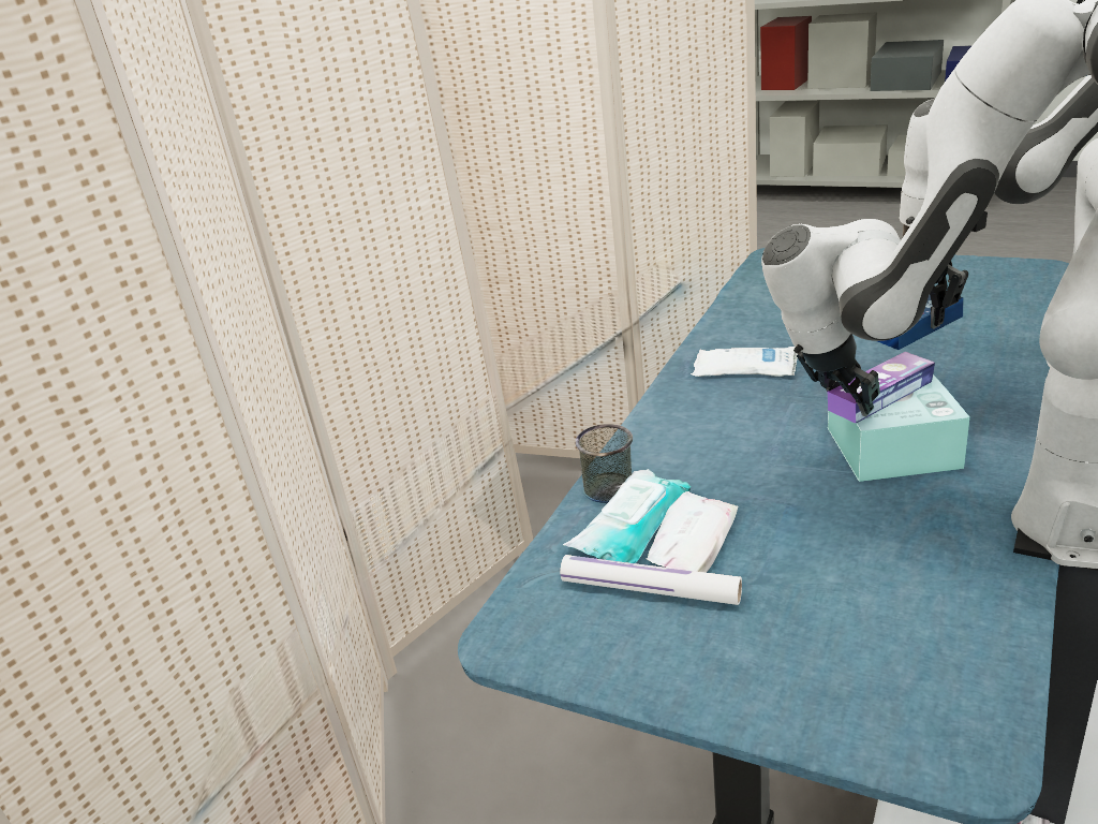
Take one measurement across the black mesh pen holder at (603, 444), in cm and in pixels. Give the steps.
True size ≈ 12.8 cm
Edge pixels: (604, 424), (604, 503)
Size in the image = 503 - 424 = 79 px
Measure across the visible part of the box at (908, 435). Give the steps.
True size ≈ 19.2 cm
Edge pixels: (845, 457), (967, 415)
Size in the image = sqrt((967 - 845)^2 + (457 - 415)^2) = 129 px
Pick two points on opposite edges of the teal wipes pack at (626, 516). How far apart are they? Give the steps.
True size ≈ 8.6 cm
Edge pixels: (610, 500), (650, 538)
Size in the image = sqrt((650 - 610)^2 + (538 - 500)^2) = 55 px
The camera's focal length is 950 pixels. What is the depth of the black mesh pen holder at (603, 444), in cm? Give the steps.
Distance = focal length * true size / size in the image = 950 * 12.8 / 79 = 153.9 cm
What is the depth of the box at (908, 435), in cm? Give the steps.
Distance = focal length * true size / size in the image = 950 * 19.2 / 129 = 141.4 cm
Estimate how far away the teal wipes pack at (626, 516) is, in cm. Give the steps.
Distance = focal length * true size / size in the image = 950 * 8.6 / 55 = 148.5 cm
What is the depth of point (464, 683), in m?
2.226
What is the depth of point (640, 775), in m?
1.946
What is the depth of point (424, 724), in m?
2.133
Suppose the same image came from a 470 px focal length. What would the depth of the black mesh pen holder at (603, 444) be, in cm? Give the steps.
Distance = focal length * true size / size in the image = 470 * 12.8 / 79 = 76.2 cm
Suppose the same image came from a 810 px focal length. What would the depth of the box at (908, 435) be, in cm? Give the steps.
Distance = focal length * true size / size in the image = 810 * 19.2 / 129 = 120.6 cm
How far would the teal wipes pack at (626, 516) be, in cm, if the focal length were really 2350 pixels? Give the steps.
Distance = focal length * true size / size in the image = 2350 * 8.6 / 55 = 367.5 cm
